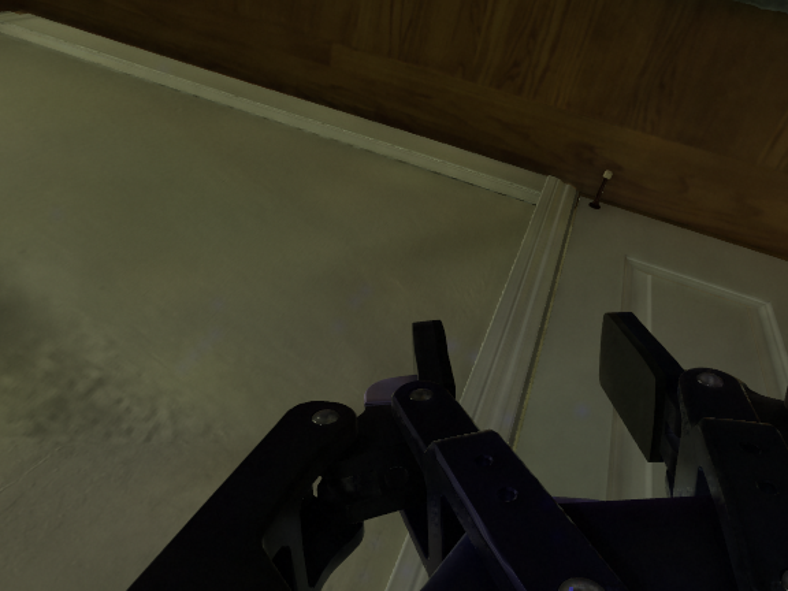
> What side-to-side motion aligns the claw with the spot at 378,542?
left by 0.051 m
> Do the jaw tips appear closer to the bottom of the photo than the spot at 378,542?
no
